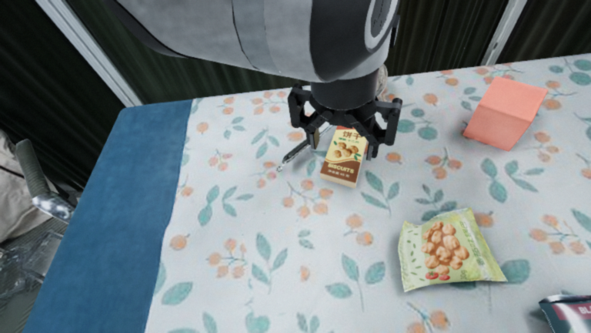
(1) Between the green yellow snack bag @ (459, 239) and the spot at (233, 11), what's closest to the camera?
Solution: the spot at (233, 11)
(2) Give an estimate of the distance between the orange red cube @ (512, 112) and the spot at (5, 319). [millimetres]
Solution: 1127 mm
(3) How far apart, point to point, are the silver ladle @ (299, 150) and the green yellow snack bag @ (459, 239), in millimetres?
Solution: 249 mm
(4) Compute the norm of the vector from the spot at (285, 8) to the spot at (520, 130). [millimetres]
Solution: 429 mm
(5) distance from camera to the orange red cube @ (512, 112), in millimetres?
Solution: 416 mm
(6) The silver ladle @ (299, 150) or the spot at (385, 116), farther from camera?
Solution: the silver ladle @ (299, 150)
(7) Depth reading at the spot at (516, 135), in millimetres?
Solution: 431 mm
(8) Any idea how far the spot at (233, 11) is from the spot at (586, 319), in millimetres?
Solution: 437 mm
